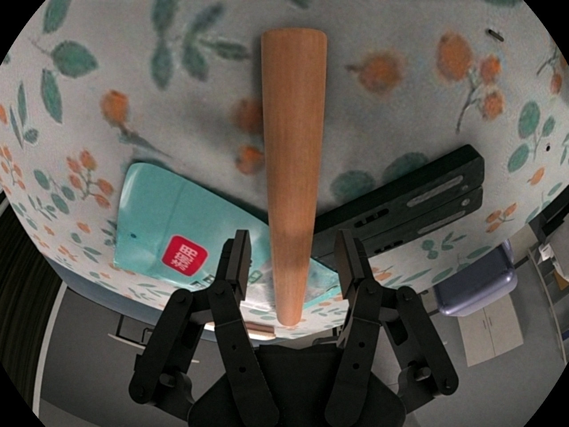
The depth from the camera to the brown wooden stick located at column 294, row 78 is 6.9 centimetres.
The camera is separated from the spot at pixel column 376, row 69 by 8.6 centimetres.
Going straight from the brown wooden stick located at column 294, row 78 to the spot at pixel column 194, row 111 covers 6.4 centimetres.
